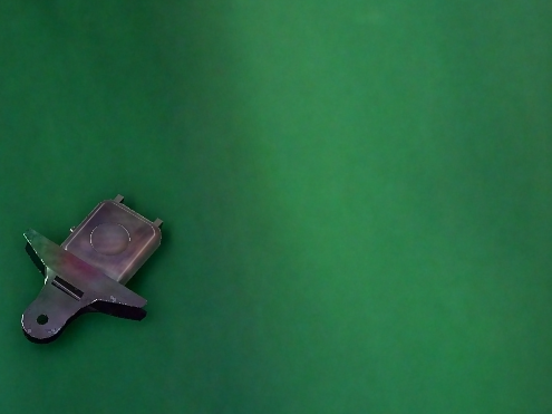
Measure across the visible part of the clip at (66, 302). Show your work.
Real span ≈ 4.6 cm
Edges: (42, 343), (90, 265)
Apparent span = √((90 - 42)² + (343 - 265)²) = 92 px
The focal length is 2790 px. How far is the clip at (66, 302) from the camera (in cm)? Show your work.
Distance = focal length · real span / apparent span = 2790 · 4.6 / 92 = 139.5 cm
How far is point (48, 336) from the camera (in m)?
1.353
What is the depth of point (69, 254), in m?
1.376
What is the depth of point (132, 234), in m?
1.386
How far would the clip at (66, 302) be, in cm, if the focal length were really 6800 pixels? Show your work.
Distance = focal length · real span / apparent span = 6800 · 4.6 / 92 = 340.0 cm
